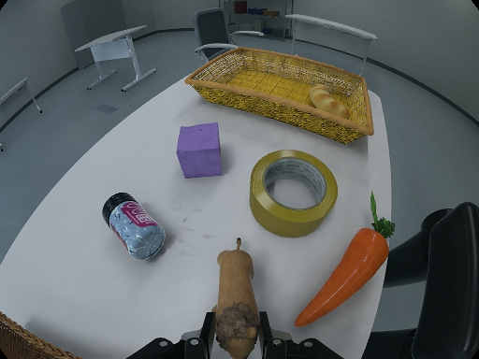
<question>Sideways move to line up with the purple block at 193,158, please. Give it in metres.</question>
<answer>Left: 0.06 metres.</answer>
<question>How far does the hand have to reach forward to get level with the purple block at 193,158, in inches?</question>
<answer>Around 5 inches.</answer>
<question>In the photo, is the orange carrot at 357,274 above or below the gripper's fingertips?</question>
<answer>Above.</answer>
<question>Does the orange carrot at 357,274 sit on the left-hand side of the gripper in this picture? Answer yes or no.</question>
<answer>No.</answer>
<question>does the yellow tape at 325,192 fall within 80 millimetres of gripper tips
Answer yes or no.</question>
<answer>No.</answer>
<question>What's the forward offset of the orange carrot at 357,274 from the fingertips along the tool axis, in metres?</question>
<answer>Around 0.03 metres.</answer>
